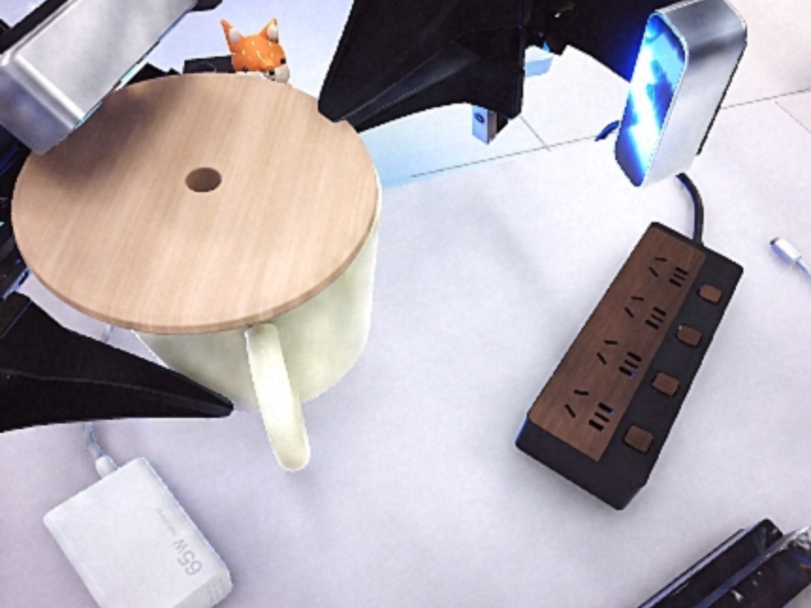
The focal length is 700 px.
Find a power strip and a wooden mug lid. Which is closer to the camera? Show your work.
Power strip: pixel (625, 351), depth ≈ 39.7 cm
Wooden mug lid: pixel (241, 211), depth ≈ 20.5 cm
Comparison: 20.5 < 39.7
Answer: wooden mug lid
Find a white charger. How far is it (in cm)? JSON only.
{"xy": [127, 567], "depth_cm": 27.7}
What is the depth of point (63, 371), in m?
0.21
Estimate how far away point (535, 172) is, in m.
0.53
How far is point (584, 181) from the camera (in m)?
0.53
